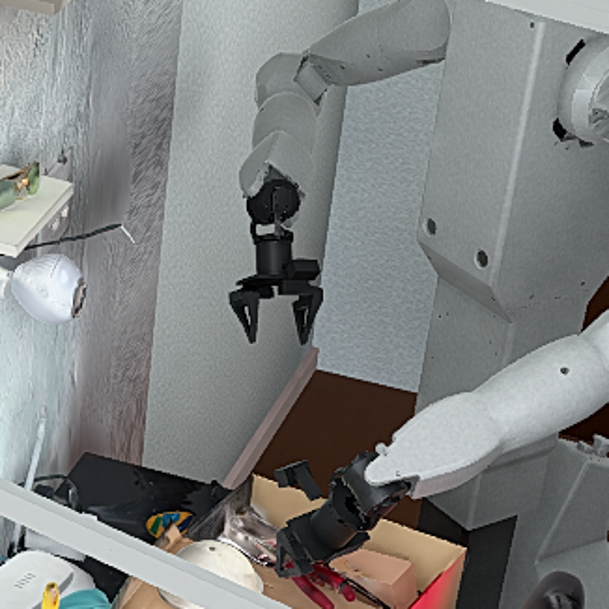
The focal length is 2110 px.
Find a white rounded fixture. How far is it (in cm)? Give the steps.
Location: (43, 277)
Opposite edges: (11, 289), (85, 289)
Size in the image = 85 - 11 = 74 px
True size: about 10.1 cm
Depth = focal length * true size / size in the image = 2110 * 10.1 / 74 = 288.0 cm
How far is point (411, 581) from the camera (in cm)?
299.2
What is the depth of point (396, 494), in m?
2.630
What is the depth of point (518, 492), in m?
3.459
